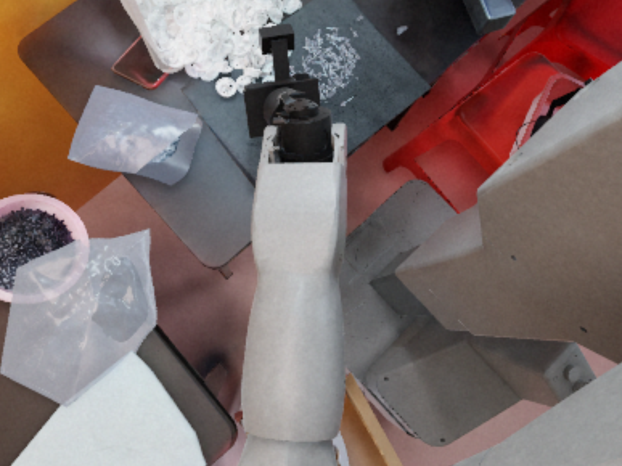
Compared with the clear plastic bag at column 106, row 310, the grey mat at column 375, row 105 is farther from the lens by 13.8 cm.
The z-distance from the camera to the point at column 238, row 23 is 80.0 cm.
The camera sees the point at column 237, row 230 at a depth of 77.1 cm.
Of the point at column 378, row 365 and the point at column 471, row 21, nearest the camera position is the point at column 471, row 21.
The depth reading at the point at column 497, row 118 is 118.8 cm.
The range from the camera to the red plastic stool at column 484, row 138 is 117.5 cm.
